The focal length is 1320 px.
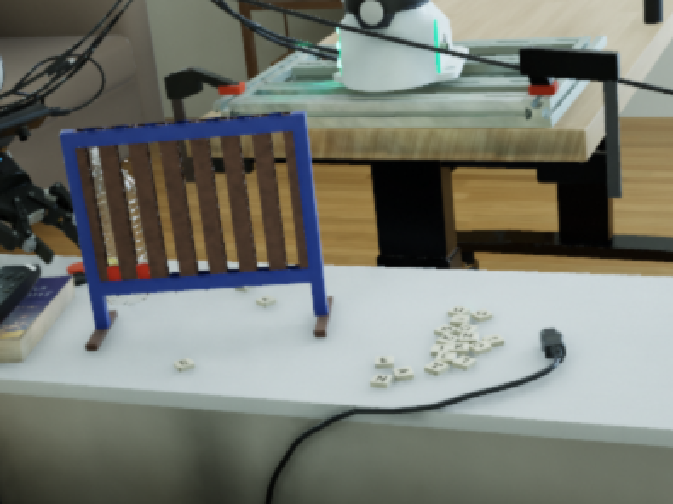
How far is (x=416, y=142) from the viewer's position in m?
1.82

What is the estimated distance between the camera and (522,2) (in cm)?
249.9

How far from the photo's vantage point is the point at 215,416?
138.4 cm

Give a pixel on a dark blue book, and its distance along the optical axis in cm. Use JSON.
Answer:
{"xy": [45, 297], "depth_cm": 159.6}

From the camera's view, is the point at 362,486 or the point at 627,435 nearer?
the point at 627,435

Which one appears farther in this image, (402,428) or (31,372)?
(31,372)

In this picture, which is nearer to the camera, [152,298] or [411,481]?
[411,481]

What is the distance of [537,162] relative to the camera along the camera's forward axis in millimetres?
1795

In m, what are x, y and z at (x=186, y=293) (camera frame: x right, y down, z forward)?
(-0.187, 0.052, 1.640)

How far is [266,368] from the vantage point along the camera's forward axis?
141.4 cm

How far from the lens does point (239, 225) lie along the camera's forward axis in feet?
4.85

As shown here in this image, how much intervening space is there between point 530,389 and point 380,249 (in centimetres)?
68.3

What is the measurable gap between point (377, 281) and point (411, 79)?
0.35 meters

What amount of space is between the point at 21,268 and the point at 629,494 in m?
0.80

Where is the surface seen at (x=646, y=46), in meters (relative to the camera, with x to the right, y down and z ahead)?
(0.484, -0.320, 2.078)

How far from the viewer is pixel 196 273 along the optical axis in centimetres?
150.4

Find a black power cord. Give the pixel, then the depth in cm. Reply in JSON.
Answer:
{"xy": [556, 343], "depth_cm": 136.0}

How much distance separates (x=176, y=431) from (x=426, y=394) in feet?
0.92

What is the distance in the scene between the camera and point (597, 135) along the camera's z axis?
1782 mm
